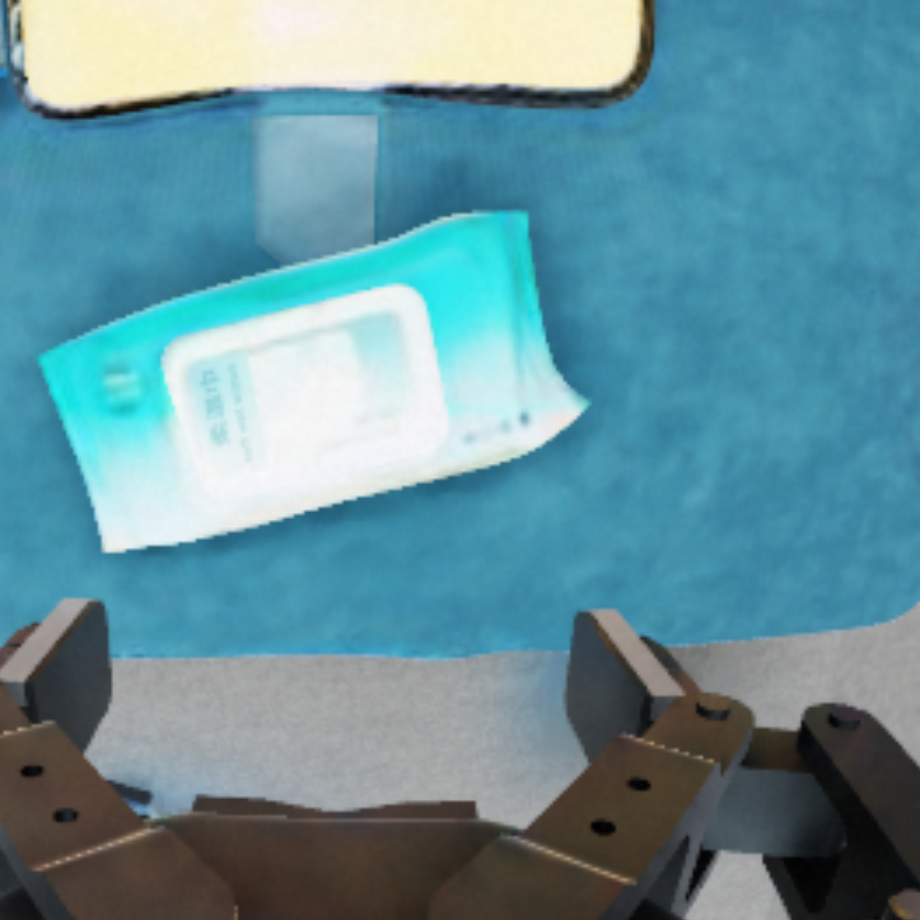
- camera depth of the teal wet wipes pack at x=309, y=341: 30.2 centimetres
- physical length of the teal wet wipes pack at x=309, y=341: 20.5 centimetres
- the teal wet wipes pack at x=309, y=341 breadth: 9.5 centimetres
